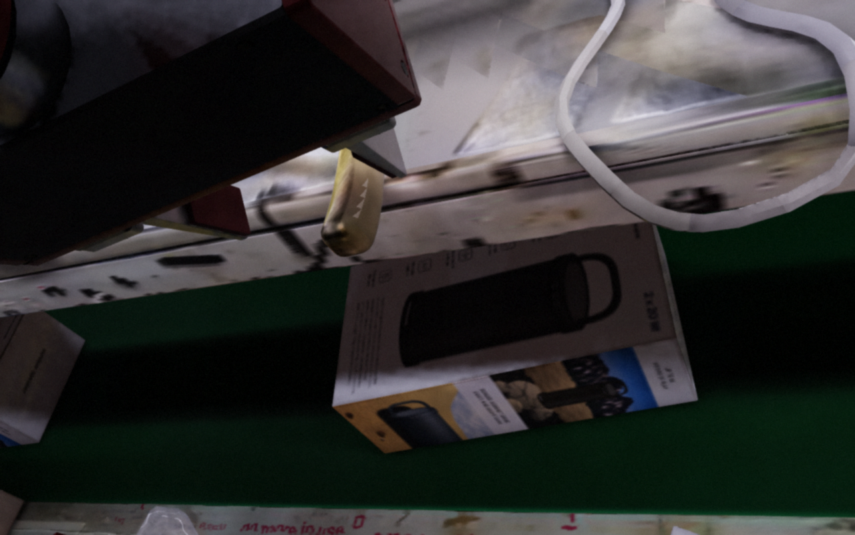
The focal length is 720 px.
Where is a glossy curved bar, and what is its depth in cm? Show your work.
Pixel: (354, 206)
Edge pixels: (330, 199), (381, 211)
Apparent size = sqrt((381 - 330)^2 + (211 - 199)^2) = 52 px
Physical size ≈ 2.5 cm
Depth = focal length * physical size / apparent size = 720 * 2.5 / 52 = 34.6 cm
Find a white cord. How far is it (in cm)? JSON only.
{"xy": [631, 200], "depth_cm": 31.2}
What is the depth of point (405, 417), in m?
0.773
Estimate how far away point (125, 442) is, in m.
1.056
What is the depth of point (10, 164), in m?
0.185
